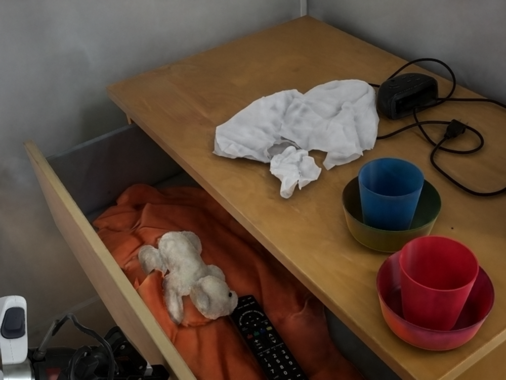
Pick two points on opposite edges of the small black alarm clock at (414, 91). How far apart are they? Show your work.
True span: about 10.5 cm
Edge pixels: (376, 105), (437, 83)
Apparent span = sqrt((437 - 376)^2 + (105 - 83)^2) = 65 px
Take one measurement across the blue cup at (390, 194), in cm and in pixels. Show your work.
True span: about 6.9 cm
Edge pixels: (360, 194), (419, 194)
Apparent span = 419 - 360 = 59 px
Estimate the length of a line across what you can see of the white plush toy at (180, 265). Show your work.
True span: about 15.3 cm
Edge pixels: (163, 234), (210, 319)
Apparent span = sqrt((210 - 163)^2 + (319 - 234)^2) = 97 px
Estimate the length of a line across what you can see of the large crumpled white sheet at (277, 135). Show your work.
True span: about 26.1 cm
Edge pixels: (214, 148), (377, 116)
Apparent span = sqrt((377 - 214)^2 + (148 - 116)^2) = 166 px
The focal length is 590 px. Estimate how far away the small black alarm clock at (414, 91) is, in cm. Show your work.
Distance from the camera = focal length * true span / apparent span = 590 * 10.5 / 65 = 95.3 cm
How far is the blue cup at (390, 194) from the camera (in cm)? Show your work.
Distance from the camera = focal length * true span / apparent span = 590 * 6.9 / 59 = 69.0 cm
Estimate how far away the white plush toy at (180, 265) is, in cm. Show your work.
Distance from the camera = focal length * true span / apparent span = 590 * 15.3 / 97 = 93.1 cm
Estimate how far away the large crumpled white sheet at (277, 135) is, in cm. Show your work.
Distance from the camera = focal length * true span / apparent span = 590 * 26.1 / 166 = 92.8 cm
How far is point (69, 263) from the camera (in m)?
1.410
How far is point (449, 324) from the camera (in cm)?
61.7
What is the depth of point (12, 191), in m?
1.230
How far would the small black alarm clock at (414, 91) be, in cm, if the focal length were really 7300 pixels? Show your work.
Distance from the camera = focal length * true span / apparent span = 7300 * 10.5 / 65 = 1179.2 cm
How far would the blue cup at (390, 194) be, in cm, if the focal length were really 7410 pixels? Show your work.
Distance from the camera = focal length * true span / apparent span = 7410 * 6.9 / 59 = 866.6 cm
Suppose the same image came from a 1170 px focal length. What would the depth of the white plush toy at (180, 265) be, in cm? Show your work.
Distance from the camera = focal length * true span / apparent span = 1170 * 15.3 / 97 = 184.5 cm
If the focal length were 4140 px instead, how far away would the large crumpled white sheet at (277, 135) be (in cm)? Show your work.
Distance from the camera = focal length * true span / apparent span = 4140 * 26.1 / 166 = 650.9 cm
